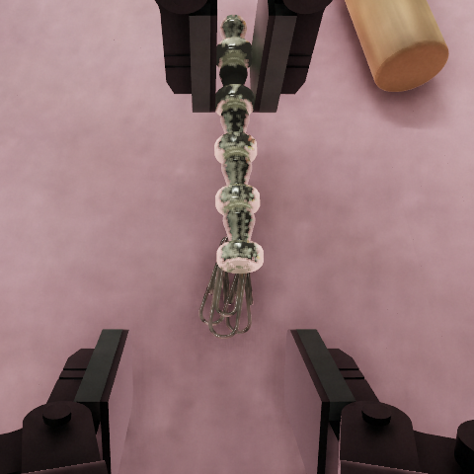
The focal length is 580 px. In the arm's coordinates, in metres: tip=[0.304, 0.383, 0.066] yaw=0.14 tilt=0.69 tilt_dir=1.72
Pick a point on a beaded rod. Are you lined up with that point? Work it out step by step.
Beaded rod: pixel (232, 57)
Going straight down, the gripper lands at: (207, 393)
Offset right in the image ≈ 0.007 m
Offset up in the image ≈ 0.089 m
Image right, in the arm's axes = (cos(yaw), sin(yaw)) = (cos(0.14), sin(0.14)) = (0.990, 0.140)
Image up, in the arm's axes = (-sin(yaw), cos(yaw)) = (-0.140, 0.990)
Move = offset right × image right + offset up × image up = 0.007 × (0.990, 0.140) + 0.089 × (-0.140, 0.990) = (-0.006, 0.089) m
Goal = tip + move = (0.304, 0.383) + (-0.006, 0.089) = (0.298, 0.472) m
Length of the move = √((-0.006)² + 0.089²) = 0.089 m
Lined up (within 0.02 m)? 0.089 ≥ 0.02, so no
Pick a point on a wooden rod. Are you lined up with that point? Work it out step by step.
Wooden rod: pixel (400, 31)
Going straight down, the gripper lands at: (207, 393)
Offset right in the image ≈ 0.066 m
Offset up in the image ≈ 0.115 m
Image right, in the arm's axes = (cos(yaw), sin(yaw)) = (cos(0.14), sin(0.14)) = (0.990, 0.140)
Image up, in the arm's axes = (-sin(yaw), cos(yaw)) = (-0.140, 0.990)
Move = offset right × image right + offset up × image up = 0.066 × (0.990, 0.140) + 0.115 × (-0.140, 0.990) = (0.049, 0.123) m
Goal = tip + move = (0.304, 0.383) + (0.049, 0.123) = (0.353, 0.506) m
Length of the move = √(0.049² + 0.123²) = 0.132 m
Lined up (within 0.02 m)? 0.132 ≥ 0.02, so no
